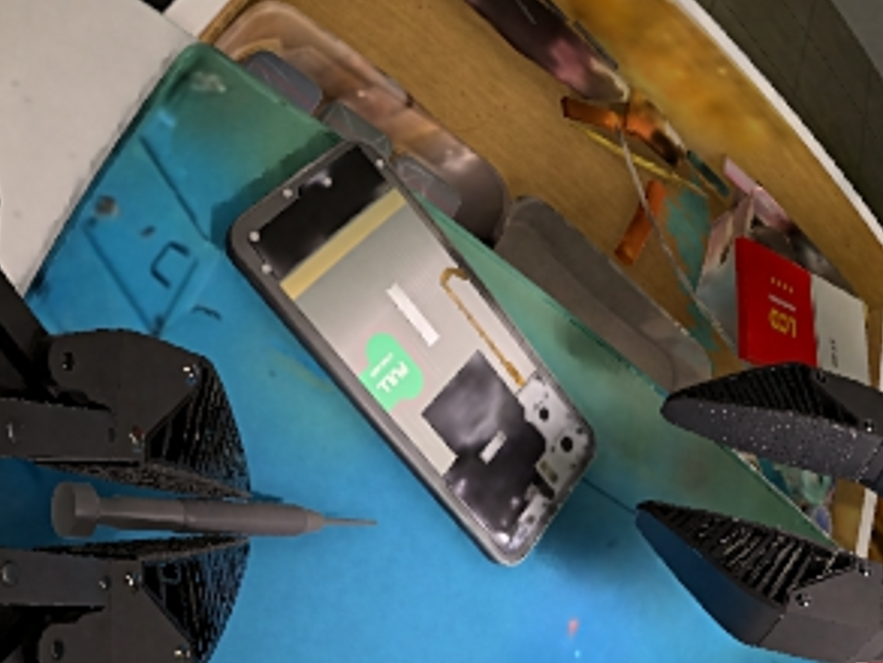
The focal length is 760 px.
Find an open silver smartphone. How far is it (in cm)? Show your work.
Pixel: (456, 366)
Edge pixels: (285, 180), (554, 517)
Size in the image = sqrt((554 - 285)^2 + (517 - 180)^2) = 431 px
Physical size: about 15.5 cm
Distance from the camera = focal length * physical size / size in the image = 760 * 15.5 / 431 = 27.3 cm
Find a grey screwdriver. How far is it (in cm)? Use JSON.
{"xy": [230, 516], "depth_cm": 19.1}
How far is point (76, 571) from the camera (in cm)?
10.9
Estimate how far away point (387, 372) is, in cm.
24.9
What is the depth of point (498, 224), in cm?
36.8
